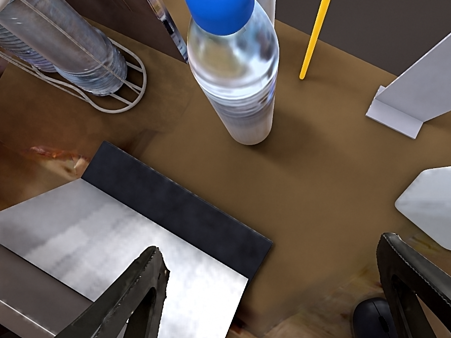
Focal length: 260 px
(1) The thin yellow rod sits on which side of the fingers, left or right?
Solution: Right
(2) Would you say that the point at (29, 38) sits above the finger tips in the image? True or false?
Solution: True
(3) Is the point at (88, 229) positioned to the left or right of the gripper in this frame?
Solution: Left
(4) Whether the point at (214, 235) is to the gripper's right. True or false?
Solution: False
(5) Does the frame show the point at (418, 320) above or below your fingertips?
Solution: Below
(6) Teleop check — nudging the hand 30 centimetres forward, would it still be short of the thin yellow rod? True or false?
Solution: False
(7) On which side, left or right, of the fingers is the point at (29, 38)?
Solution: Left
